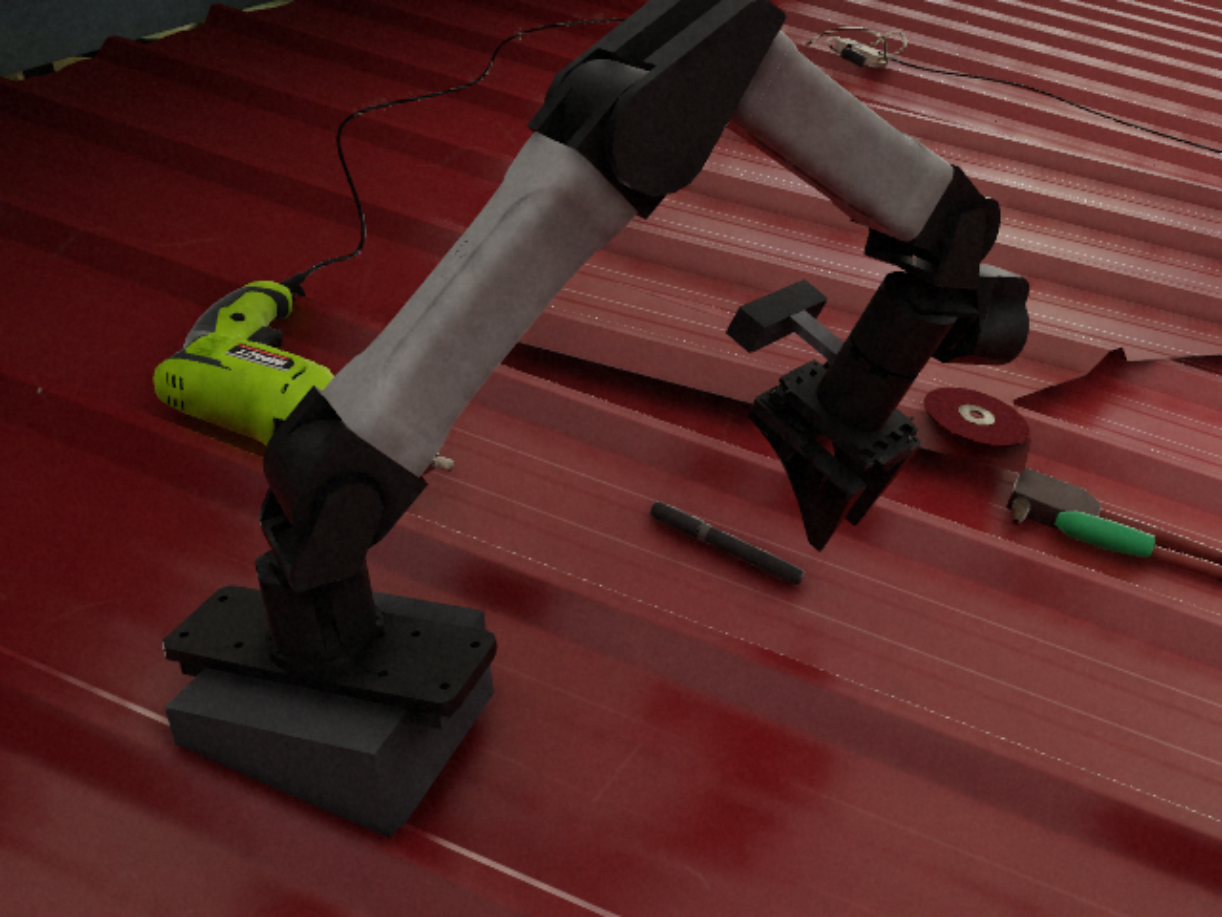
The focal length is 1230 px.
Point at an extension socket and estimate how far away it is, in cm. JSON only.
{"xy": [856, 58], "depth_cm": 237.7}
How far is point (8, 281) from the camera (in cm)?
119.0
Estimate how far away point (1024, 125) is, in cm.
236.6
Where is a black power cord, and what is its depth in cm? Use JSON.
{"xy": [300, 277], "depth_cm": 121.4}
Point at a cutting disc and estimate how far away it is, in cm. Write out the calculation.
Position in the image: (1014, 430)
Edges: (924, 399), (1028, 434)
Size in the image = sqrt((1028 - 924)^2 + (434 - 399)^2) = 110 px
True size ≈ 10.4 cm
Distance from the camera = focal length * true size / size in the image = 1230 * 10.4 / 110 = 116.3 cm
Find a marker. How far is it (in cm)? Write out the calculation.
Position in the image: (734, 549)
Edges: (698, 529), (801, 578)
Size in the image = sqrt((801 - 698)^2 + (578 - 529)^2) = 114 px
True size ≈ 9.4 cm
Distance from the camera = focal length * true size / size in the image = 1230 * 9.4 / 114 = 101.4 cm
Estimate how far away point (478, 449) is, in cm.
109.2
